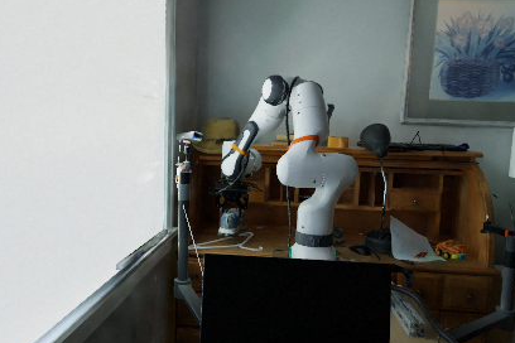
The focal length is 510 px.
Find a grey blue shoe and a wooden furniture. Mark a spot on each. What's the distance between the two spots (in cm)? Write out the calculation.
Grey blue shoe: pixel (226, 227), depth ~ 211.8 cm
Wooden furniture: pixel (408, 202), depth ~ 227.6 cm
Difference across the image ~ 82.3 cm
Depth difference = 227.6 - 211.8 = 15.8 cm
Distance = sqrt(difference across the image**2 + depth difference**2) = sqrt(82.3**2 + 15.8**2) = 83.8 cm
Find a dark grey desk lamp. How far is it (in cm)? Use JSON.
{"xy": [378, 143], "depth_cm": 210.2}
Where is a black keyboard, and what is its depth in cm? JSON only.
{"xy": [453, 149], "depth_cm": 221.8}
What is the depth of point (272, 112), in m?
1.84
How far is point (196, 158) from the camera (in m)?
2.31
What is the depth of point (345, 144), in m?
2.25
